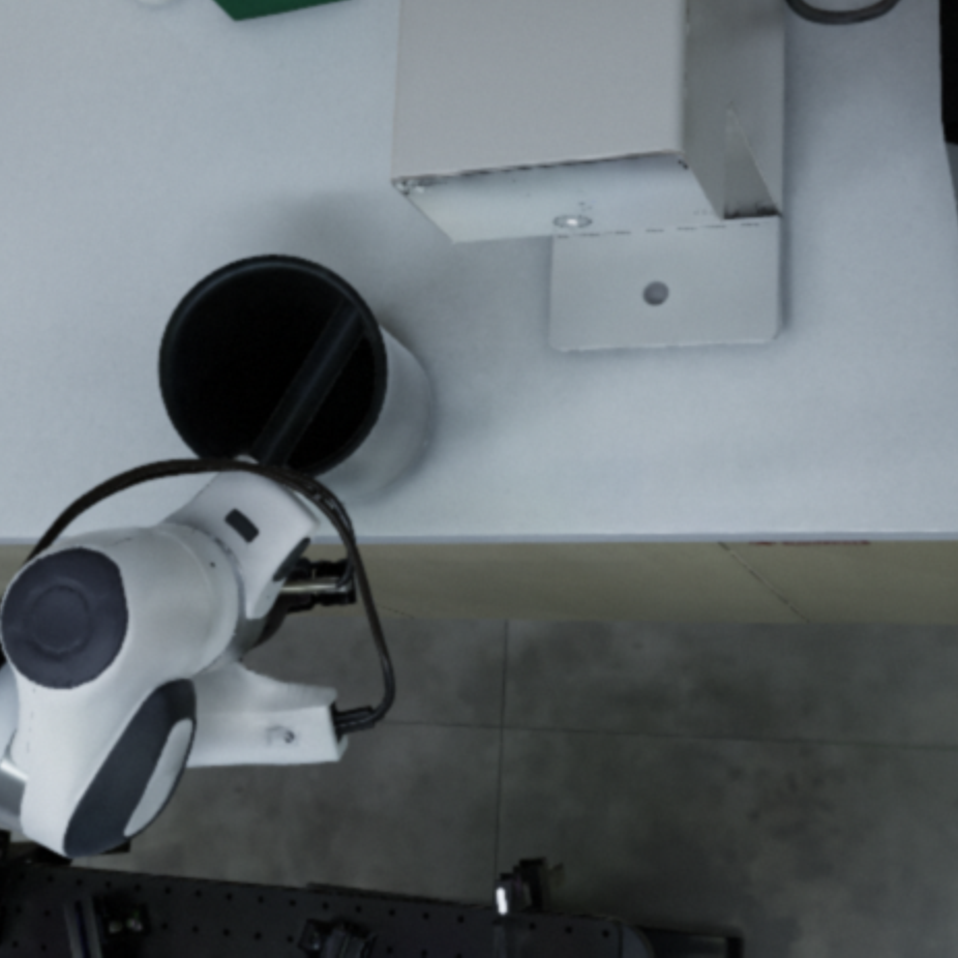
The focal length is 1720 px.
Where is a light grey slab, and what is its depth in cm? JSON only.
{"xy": [779, 296], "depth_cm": 129.1}
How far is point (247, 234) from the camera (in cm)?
150.4
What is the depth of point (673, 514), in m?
1.31
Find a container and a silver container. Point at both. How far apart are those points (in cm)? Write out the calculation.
Container: pixel (303, 400), depth ≈ 128.4 cm
Silver container: pixel (412, 408), depth ≈ 135.6 cm
Offset across the image ≈ 8.4 cm
Depth offset = 135.6 - 128.4 = 7.2 cm
Straight-line distance = sqrt(offset across the image^2 + depth offset^2) = sqrt(8.4^2 + 7.2^2) = 11.1 cm
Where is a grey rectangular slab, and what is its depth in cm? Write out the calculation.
Position in the image: (586, 305)
Edge pixels: (552, 289), (775, 279)
Size in the image = sqrt((775 - 552)^2 + (289 - 279)^2) = 223 px
Physical size ≈ 17.2 cm
Distance = focal length * physical size / size in the image = 1720 * 17.2 / 223 = 132.7 cm
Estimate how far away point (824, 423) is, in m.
1.28
